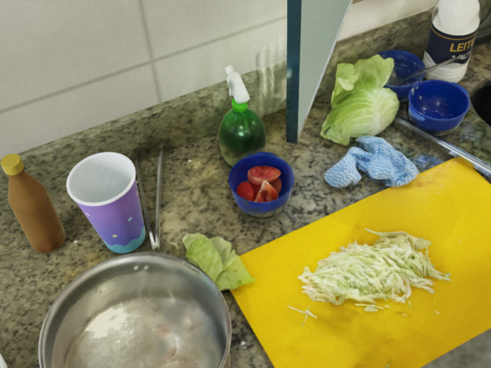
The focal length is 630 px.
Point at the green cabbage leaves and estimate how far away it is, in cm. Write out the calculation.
Position in the image: (370, 102)
Edges: (321, 128), (398, 100)
Size in the image = sqrt((398 - 321)**2 + (128 - 100)**2) = 82 px
Actual size ~ 15.3 cm
Depth = focal length * actual size / size in the image = 630 * 15.3 / 82 = 117.5 cm
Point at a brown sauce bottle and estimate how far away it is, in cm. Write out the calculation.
Position in the image: (37, 223)
Edges: (13, 211), (48, 193)
Size in the image = sqrt((48 - 13)**2 + (211 - 193)**2) = 39 px
Actual size ~ 5.8 cm
Depth = focal length * actual size / size in the image = 630 * 5.8 / 39 = 93.7 cm
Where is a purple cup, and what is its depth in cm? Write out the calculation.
Position in the image: (106, 182)
Edges: (85, 158), (144, 238)
Size in the image = sqrt((144 - 85)**2 + (238 - 158)**2) = 99 px
Actual size ~ 16.8 cm
Depth = focal length * actual size / size in the image = 630 * 16.8 / 99 = 106.9 cm
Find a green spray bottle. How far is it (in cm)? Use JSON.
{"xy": [237, 144], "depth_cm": 109.6}
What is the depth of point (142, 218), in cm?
102.7
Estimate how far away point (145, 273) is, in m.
0.936
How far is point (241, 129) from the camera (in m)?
1.083
